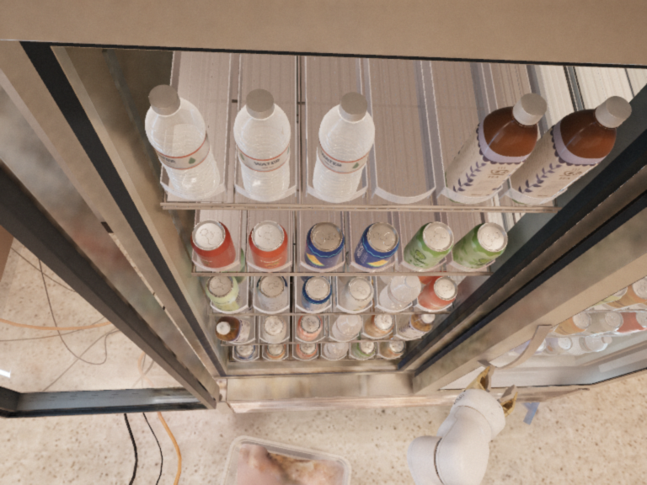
Q: Can you estimate how far the spot at (540, 160) is from the navy can at pixel (332, 237)?
A: ~33.5 centimeters
Q: I want the one farther from the camera, the red can at pixel (211, 235) or the tea bottle at pixel (564, 157).
A: The red can
Q: Can you estimate how far the water bottle at pixel (171, 125) is from the red can at pixel (211, 235)?
A: ~29.4 centimeters
